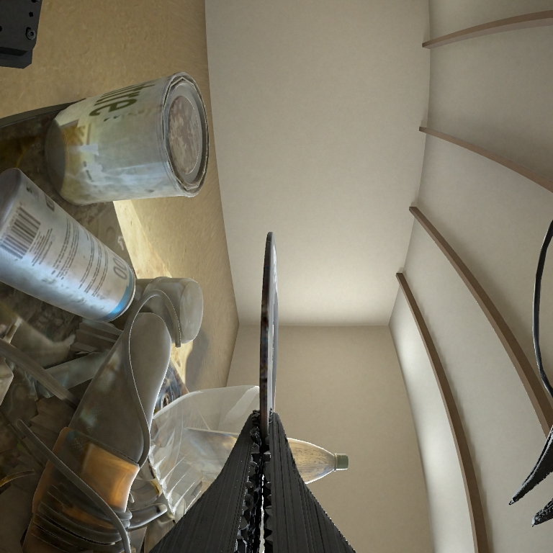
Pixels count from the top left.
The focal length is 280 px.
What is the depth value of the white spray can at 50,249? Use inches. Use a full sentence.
The white spray can at 50,249 lies at roughly 5.3 inches from the camera.

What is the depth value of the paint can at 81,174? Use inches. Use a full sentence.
The paint can at 81,174 lies at roughly 7.2 inches from the camera.

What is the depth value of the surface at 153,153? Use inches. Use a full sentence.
The surface at 153,153 lies at roughly 6.7 inches from the camera.

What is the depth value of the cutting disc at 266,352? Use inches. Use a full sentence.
The cutting disc at 266,352 lies at roughly 3.0 inches from the camera.

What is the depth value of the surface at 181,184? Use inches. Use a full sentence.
The surface at 181,184 lies at roughly 8.1 inches from the camera.

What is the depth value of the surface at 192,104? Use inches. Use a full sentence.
The surface at 192,104 lies at roughly 8.5 inches from the camera.

